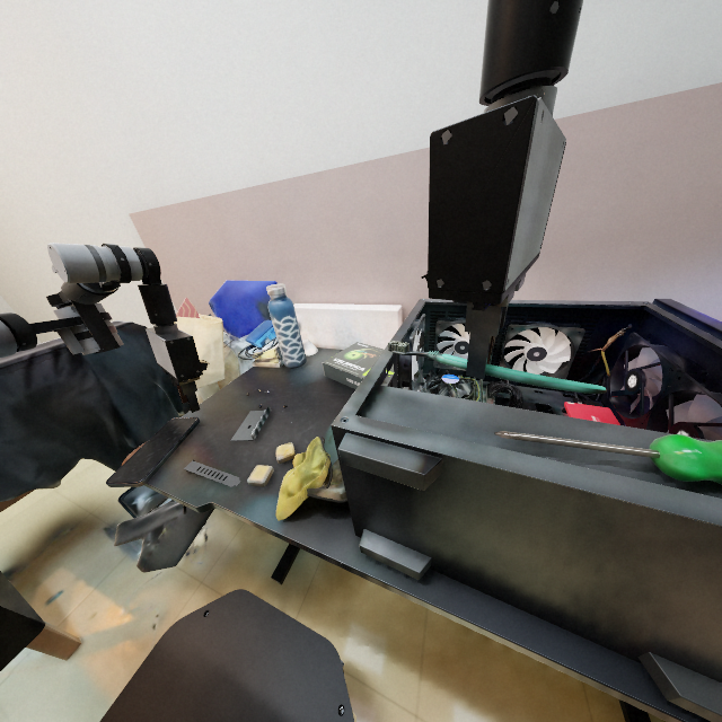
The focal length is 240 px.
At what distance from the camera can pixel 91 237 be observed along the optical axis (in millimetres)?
1110

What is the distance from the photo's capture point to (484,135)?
10.4 cm

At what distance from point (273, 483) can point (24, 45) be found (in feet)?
5.163

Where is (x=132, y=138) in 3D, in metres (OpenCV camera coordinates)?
(-0.754, -0.735, 0.776)

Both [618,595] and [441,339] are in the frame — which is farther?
[441,339]

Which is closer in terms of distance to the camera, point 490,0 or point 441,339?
point 490,0

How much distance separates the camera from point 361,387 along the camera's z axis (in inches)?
10.48

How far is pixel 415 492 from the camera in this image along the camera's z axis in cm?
21.9

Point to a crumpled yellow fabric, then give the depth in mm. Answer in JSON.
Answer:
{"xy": [308, 469], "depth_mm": 357}

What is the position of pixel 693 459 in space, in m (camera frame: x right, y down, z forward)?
(0.205, 0.061, 0.145)

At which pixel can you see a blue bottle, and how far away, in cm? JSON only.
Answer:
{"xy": [289, 349], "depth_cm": 70.3}

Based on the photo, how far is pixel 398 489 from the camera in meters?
0.227

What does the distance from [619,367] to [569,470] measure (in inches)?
16.36

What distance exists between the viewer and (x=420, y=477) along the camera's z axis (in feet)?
0.577

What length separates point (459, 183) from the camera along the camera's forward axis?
0.384 feet

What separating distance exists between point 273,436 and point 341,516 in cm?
23.0

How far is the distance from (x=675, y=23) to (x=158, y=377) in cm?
137.5

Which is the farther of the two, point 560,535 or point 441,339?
point 441,339

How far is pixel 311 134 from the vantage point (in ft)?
1.934
